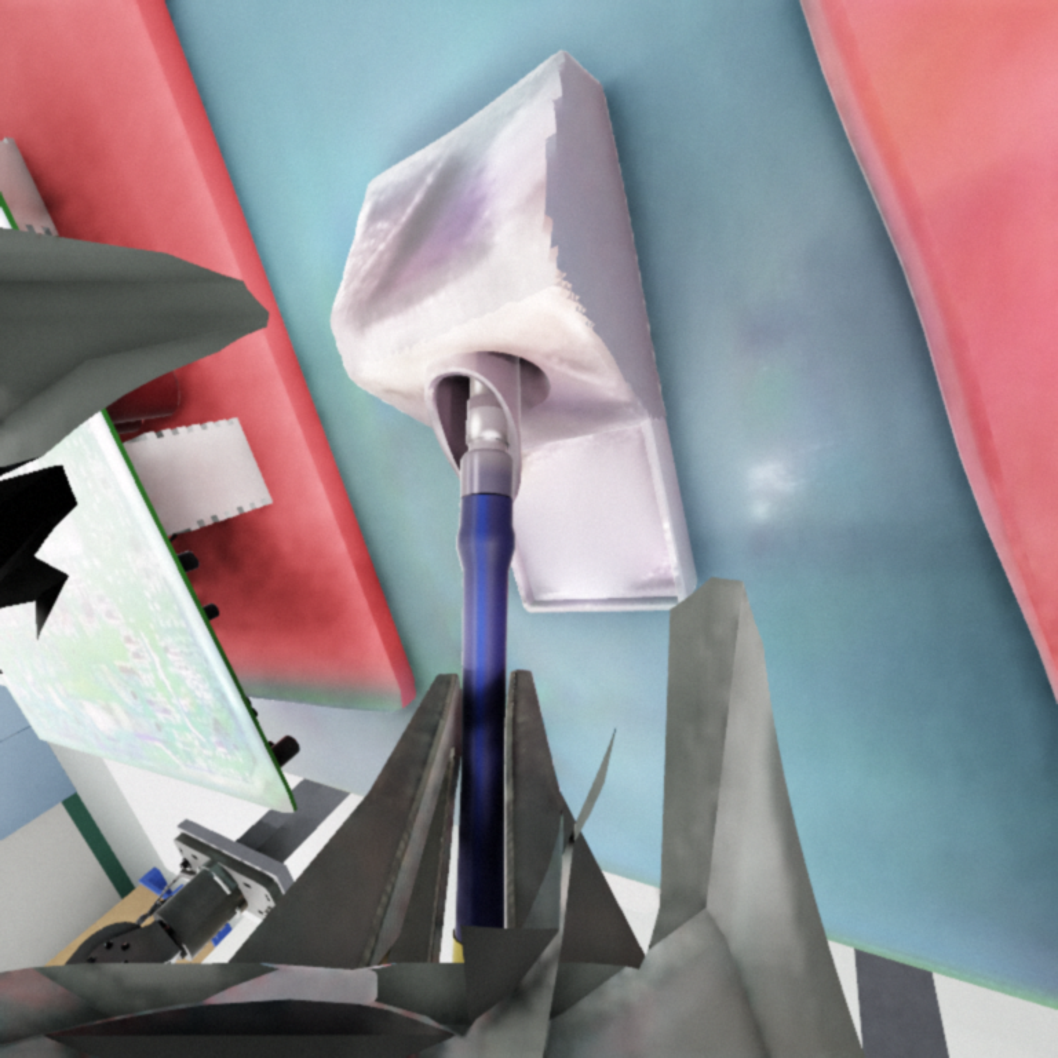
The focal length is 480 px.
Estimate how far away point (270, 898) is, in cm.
49.0
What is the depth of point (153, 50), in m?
0.19
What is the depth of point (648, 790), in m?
0.22
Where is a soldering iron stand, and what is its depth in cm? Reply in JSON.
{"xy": [536, 181], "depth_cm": 9.8}
